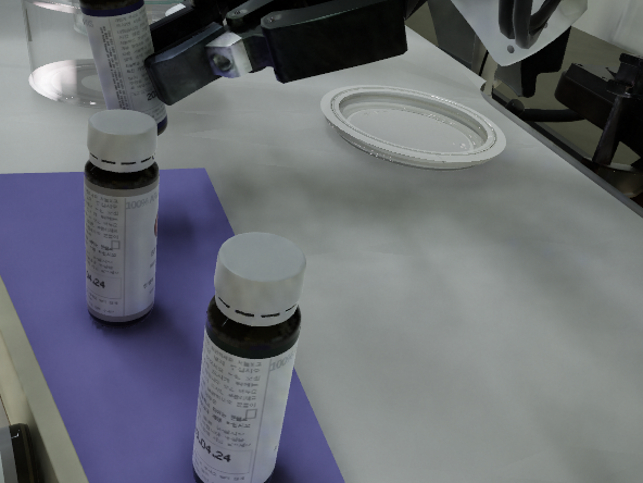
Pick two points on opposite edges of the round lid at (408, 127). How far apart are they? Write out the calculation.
True span ≈ 12.8 cm
Edge pixels: (320, 105), (501, 151)
Apparent span = √((501 − 320)² + (151 − 105)²) = 187 px
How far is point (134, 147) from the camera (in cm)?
19.8
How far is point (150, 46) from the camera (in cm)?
25.7
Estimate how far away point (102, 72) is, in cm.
25.4
